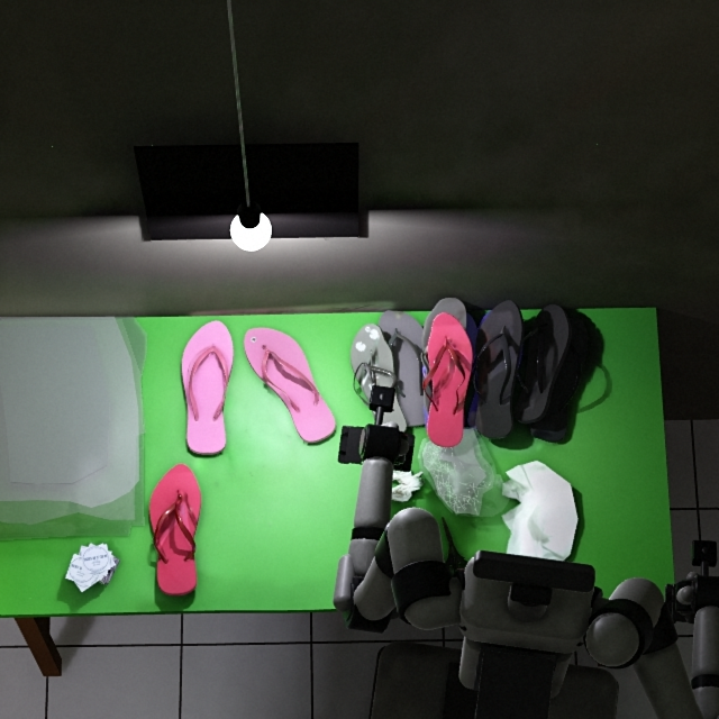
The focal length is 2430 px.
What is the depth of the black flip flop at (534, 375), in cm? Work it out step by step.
Physical size ≈ 23.8 cm
Edge pixels: (519, 422), (558, 305)
Size in pixels = √((558 − 519)² + (422 − 305)²) = 123 px
Depth = focal length × physical size ÷ size in pixels = 2430 × 23.8 ÷ 123 = 470.2 cm
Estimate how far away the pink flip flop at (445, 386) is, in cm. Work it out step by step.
Physical size ≈ 23.7 cm
Edge pixels: (438, 445), (454, 316)
Size in pixels = √((454 − 438)² + (445 − 316)²) = 130 px
Depth = focal length × physical size ÷ size in pixels = 2430 × 23.7 ÷ 130 = 443.0 cm
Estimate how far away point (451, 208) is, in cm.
412.6
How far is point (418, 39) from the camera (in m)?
3.567
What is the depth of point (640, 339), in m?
4.535
